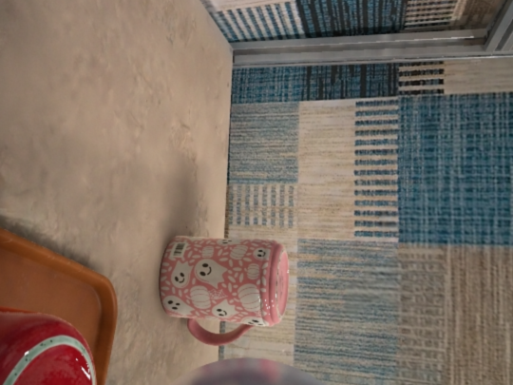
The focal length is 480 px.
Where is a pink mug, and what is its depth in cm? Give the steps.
Position in the image: (229, 272)
Endpoints: (158, 289), (287, 293)
Span in pixels = √((287 − 158)² + (293 − 289)²) = 129 px
Actual span ≈ 13.5 cm
Depth = focal length × actual span ÷ span in pixels = 480 × 13.5 ÷ 129 = 50.2 cm
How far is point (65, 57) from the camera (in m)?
0.336
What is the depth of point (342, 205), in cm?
71.1
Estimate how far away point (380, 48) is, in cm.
69.4
